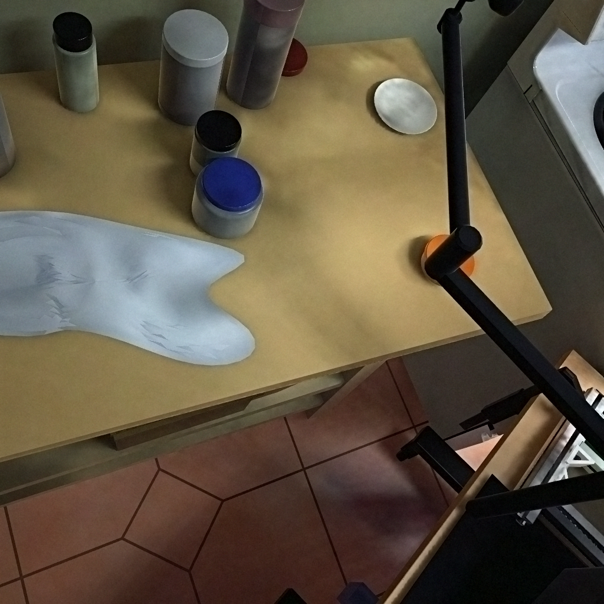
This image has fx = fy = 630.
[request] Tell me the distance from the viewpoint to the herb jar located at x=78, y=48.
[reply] 30.3 inches.
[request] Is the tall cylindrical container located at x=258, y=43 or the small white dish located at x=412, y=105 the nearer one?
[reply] The tall cylindrical container.
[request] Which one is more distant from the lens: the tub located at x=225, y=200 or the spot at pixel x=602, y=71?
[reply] The spot at pixel x=602, y=71.
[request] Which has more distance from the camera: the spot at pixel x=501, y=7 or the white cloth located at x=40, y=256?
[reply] The white cloth located at x=40, y=256.
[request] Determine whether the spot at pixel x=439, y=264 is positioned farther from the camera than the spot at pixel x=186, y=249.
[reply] No.
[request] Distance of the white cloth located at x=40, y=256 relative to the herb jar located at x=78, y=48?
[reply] 10.3 inches.
